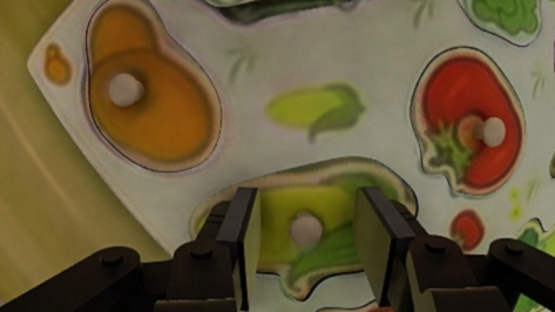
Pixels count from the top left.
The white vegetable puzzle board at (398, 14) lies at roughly 10.6 centimetres from the camera.
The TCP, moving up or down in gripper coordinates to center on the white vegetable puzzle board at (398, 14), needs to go 6.8 centimetres up.
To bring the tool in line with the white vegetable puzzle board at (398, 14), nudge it right.
